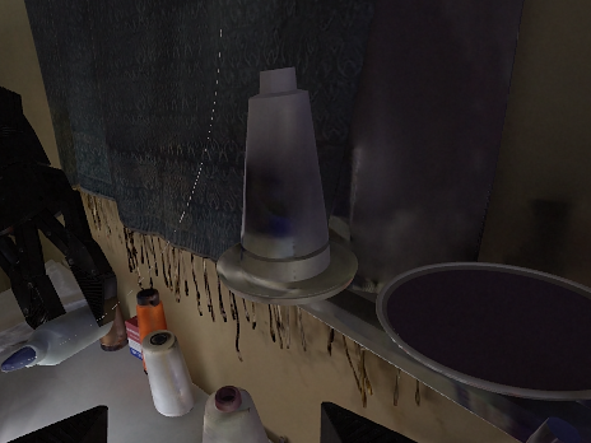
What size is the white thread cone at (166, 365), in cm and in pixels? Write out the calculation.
True span ≈ 11.2 cm
Opposite edges: (158, 329), (179, 416)
Span in pixels = √((179 − 158)² + (416 − 329)²) = 89 px
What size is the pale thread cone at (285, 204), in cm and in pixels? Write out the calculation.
True span ≈ 13.1 cm
Opposite edges: (285, 69), (285, 282)
Span in pixels = 282 − 69 = 213 px
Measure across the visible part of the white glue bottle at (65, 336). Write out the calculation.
True span ≈ 3.5 cm
Opposite edges: (55, 318), (75, 353)
Span in pixels = √((75 − 55)² + (353 − 318)²) = 40 px
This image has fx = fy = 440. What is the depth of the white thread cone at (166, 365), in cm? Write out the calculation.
Distance = focal length × true span / span in pixels = 440 × 11.2 / 89 = 55.4 cm
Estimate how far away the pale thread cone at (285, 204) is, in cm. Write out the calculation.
Distance = focal length × true span / span in pixels = 440 × 13.1 / 213 = 27.1 cm
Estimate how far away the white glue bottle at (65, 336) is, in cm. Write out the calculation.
Distance = focal length × true span / span in pixels = 440 × 3.5 / 40 = 38.5 cm
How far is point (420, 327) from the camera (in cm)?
21.5
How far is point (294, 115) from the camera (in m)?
0.258
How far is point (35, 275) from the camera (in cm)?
42.6
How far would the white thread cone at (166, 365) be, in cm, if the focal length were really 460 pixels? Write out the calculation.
Distance = focal length × true span / span in pixels = 460 × 11.2 / 89 = 57.9 cm
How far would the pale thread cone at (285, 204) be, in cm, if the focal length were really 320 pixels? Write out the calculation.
Distance = focal length × true span / span in pixels = 320 × 13.1 / 213 = 19.7 cm
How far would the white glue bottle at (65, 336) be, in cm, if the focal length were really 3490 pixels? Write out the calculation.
Distance = focal length × true span / span in pixels = 3490 × 3.5 / 40 = 305.4 cm
